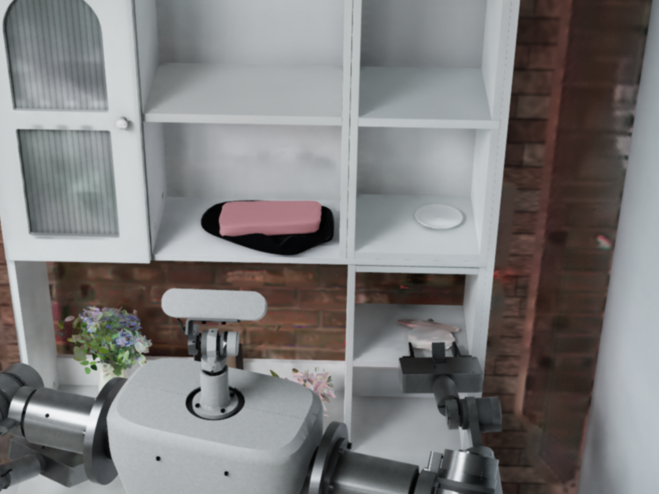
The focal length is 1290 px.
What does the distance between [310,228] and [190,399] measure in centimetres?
76.6

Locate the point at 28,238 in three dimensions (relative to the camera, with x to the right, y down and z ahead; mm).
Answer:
(-612, -17, 2601)

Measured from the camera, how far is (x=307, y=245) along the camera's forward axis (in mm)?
2648

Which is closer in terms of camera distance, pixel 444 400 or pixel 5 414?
pixel 5 414

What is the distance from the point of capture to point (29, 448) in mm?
2551

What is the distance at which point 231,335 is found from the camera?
1.919m

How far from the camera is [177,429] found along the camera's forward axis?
193.2 centimetres

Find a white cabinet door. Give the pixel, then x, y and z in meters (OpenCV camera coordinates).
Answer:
(41, 133), at (-0.559, -0.220, 2.483)

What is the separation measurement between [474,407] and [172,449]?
0.745 metres

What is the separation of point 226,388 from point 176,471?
0.479 feet

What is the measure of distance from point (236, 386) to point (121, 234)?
0.677m

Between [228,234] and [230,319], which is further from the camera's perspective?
[228,234]

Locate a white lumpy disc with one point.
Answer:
(423, 334)

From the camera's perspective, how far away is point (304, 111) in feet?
8.151

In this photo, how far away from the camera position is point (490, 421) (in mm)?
2471

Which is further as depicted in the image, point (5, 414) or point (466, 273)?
point (466, 273)

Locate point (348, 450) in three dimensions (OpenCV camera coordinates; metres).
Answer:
(0.030, 0.322, 2.035)

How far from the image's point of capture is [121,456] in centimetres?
197.6

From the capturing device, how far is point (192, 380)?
203.4 cm

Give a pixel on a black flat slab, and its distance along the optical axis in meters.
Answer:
(311, 239), 2.639 meters

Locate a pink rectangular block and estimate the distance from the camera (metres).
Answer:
(274, 218), 2.690 metres
